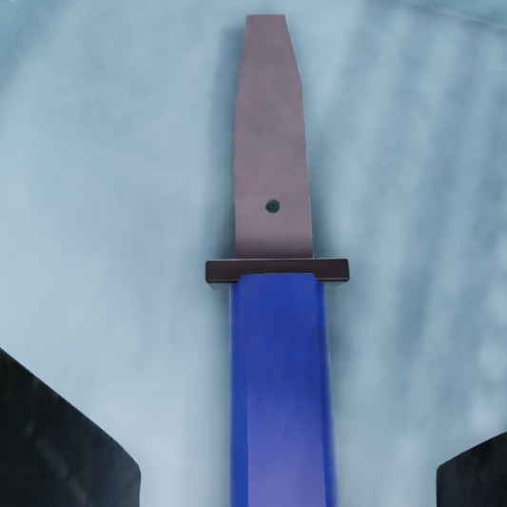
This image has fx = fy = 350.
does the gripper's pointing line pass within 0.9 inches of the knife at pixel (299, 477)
Yes.
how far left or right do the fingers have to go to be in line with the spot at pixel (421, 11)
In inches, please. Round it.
2 inches right.
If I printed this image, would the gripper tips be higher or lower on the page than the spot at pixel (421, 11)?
Lower.
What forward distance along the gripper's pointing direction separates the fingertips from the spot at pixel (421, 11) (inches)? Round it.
2 inches.
